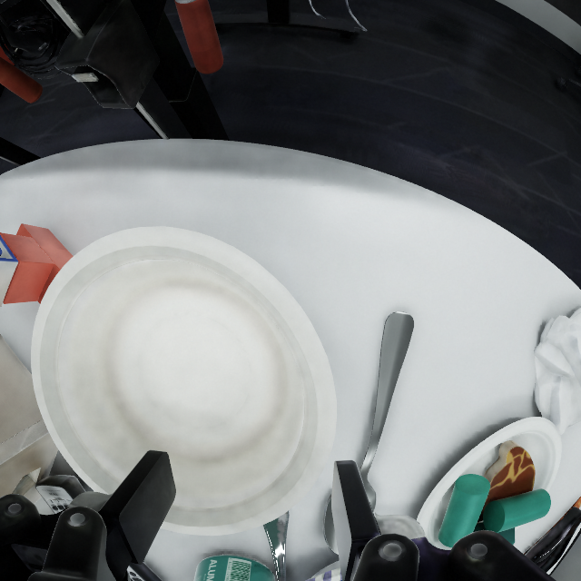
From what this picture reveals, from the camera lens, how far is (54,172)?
170mm

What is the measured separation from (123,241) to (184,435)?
12.5 cm

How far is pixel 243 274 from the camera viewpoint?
11.1 centimetres

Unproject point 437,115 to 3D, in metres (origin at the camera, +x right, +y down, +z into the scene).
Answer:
(0.544, -0.649, 0.902)

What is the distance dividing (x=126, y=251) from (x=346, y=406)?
149 millimetres

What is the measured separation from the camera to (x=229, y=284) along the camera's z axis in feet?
0.482

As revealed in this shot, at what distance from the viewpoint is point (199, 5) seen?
0.381ft

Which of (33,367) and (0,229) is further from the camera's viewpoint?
(0,229)

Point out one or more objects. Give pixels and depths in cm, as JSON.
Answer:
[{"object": "red block", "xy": [31, 289], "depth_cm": 13.2}, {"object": "green cylinder", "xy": [536, 499], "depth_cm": 14.4}, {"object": "spoon", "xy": [394, 339], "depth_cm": 17.0}, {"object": "white bowl", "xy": [219, 347], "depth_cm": 16.8}]

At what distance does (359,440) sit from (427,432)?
48 millimetres

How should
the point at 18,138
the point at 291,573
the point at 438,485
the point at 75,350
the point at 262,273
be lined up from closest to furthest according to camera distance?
the point at 262,273 → the point at 75,350 → the point at 438,485 → the point at 291,573 → the point at 18,138

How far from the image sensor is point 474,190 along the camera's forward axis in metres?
0.912

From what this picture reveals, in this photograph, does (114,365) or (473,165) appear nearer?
(114,365)

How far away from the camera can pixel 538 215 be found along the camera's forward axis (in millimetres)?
914

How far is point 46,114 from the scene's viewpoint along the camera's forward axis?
2.934 ft

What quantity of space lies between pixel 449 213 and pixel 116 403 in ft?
0.802

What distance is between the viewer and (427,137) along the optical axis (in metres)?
0.905

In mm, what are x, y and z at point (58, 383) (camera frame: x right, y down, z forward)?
(-124, 50, 123)
